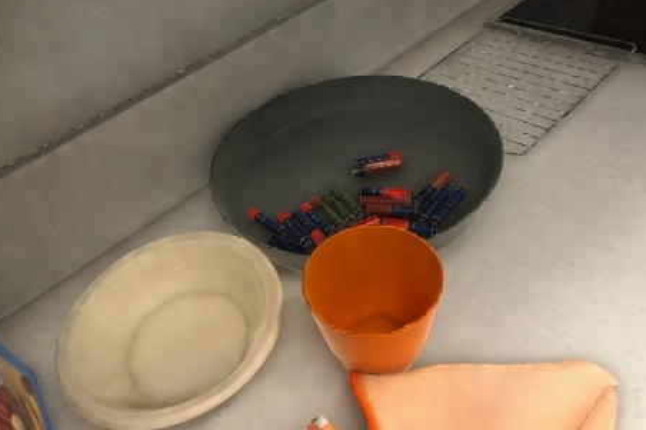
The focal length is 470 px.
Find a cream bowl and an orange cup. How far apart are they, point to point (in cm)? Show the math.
Cream bowl: at (122, 369), depth: about 33.9 cm
Orange cup: at (386, 319), depth: about 33.7 cm
Offset in the image plane: about 19.2 cm
Depth offset = 33.9 - 33.7 = 0.2 cm
Total distance = sqrt(offset in the image plane^2 + depth offset^2) = sqrt(19.2^2 + 0.2^2) = 19.2 cm
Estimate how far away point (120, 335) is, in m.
0.355
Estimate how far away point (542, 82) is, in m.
0.504
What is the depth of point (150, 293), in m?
0.374
